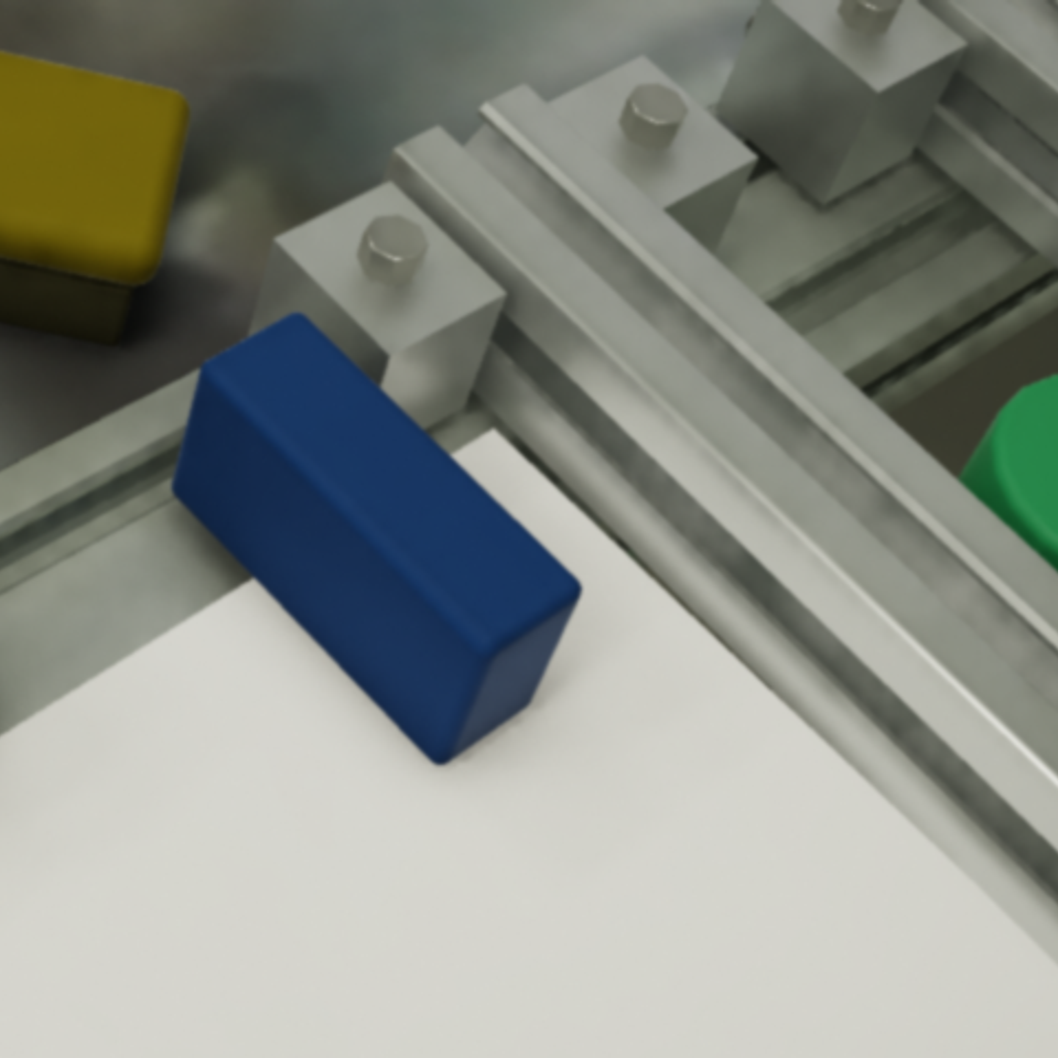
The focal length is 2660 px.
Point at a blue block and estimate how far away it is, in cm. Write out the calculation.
Location: (362, 567)
Edges: (200, 366), (533, 698)
Size in pixels = √((533 - 200)² + (698 - 366)²) = 470 px
True size ≈ 6.6 cm
Depth = focal length · true size / size in pixels = 2660 · 6.6 / 470 = 37.4 cm
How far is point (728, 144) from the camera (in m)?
0.43
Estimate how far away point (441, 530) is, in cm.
36.3
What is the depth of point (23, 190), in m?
0.40
